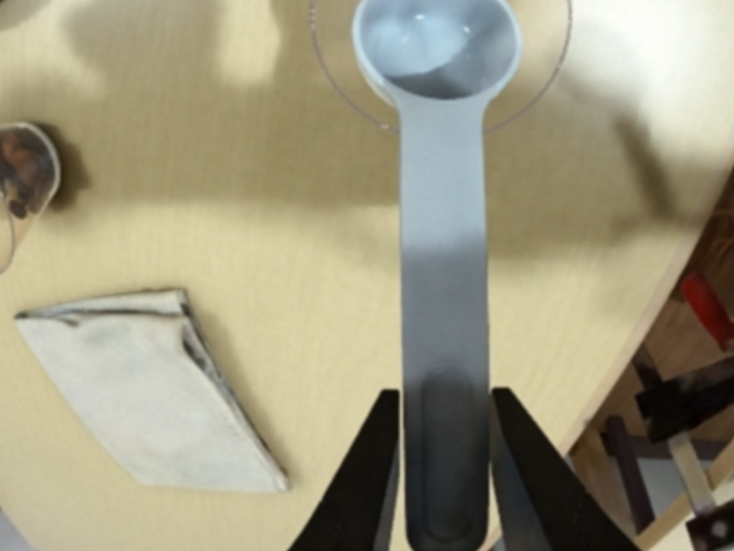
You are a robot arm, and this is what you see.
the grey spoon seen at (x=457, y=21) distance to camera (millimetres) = 130
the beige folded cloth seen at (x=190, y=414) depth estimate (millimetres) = 360
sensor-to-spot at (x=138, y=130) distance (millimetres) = 253
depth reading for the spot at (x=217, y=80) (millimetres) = 233
